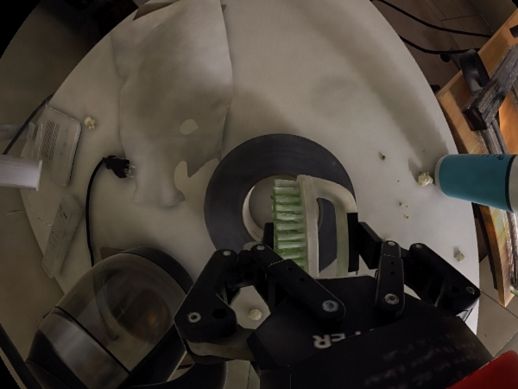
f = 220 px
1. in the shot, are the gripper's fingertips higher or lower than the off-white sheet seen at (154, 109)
Lower.
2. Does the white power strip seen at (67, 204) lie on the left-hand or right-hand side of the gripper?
Left.
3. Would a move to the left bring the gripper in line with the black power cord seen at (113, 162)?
Yes.
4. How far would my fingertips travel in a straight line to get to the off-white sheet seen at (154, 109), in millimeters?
239 millimeters.
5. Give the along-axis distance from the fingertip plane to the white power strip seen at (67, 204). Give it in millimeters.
61 millimeters.
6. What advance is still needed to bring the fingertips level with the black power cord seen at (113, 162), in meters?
0.080 meters.
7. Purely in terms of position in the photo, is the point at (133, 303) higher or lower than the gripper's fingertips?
Lower.
